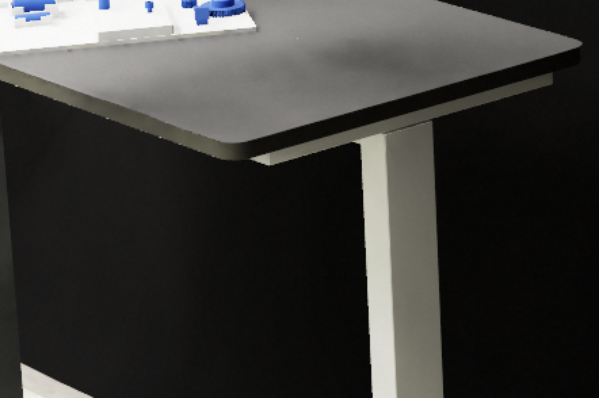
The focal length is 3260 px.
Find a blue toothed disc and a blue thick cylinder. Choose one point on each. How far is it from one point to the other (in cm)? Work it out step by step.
Blue toothed disc: pixel (228, 2), depth ≈ 450.8 cm
Blue thick cylinder: pixel (34, 4), depth ≈ 455.0 cm
Gap across the image ≈ 26.8 cm
Depth gap = 455.0 − 450.8 = 4.2 cm
Distance = √(gap across the image² + depth gap²) = √(26.8² + 4.2²) = 27.1 cm
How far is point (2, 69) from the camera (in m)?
4.385
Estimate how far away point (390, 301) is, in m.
4.178
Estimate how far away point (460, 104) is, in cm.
418.1
